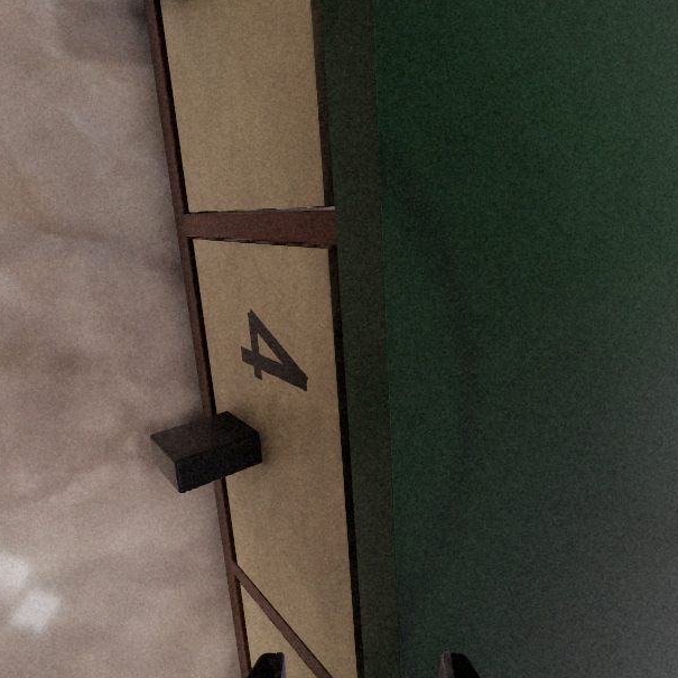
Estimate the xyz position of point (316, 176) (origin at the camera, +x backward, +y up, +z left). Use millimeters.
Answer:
(-89, 28, 4)

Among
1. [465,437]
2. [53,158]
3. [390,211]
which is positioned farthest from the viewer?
[53,158]

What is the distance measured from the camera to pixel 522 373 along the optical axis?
10.5 centimetres

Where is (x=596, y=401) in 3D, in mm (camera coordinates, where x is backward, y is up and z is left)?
(-127, -16, -64)

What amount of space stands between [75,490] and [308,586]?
0.072 meters

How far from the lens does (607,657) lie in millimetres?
162

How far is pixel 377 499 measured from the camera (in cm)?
9.3

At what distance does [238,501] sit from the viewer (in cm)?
15.5

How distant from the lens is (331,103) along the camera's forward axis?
8.0 cm

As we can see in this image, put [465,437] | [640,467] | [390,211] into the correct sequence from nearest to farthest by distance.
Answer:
[390,211], [465,437], [640,467]

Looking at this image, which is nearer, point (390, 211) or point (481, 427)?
point (390, 211)

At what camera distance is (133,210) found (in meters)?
0.142

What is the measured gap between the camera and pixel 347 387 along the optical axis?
93 millimetres

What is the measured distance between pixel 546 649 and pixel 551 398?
71mm

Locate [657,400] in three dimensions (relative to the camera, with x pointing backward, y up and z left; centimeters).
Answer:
(-14.9, -1.8, -9.2)

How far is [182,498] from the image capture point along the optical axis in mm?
166

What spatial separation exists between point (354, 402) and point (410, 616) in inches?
1.69

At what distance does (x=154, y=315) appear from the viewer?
0.494 feet

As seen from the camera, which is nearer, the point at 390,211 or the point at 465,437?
the point at 390,211

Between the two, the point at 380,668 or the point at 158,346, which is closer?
the point at 380,668

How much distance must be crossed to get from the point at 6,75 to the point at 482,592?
0.159 meters

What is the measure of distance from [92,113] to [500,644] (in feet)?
0.537

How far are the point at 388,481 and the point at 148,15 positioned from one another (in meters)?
0.130
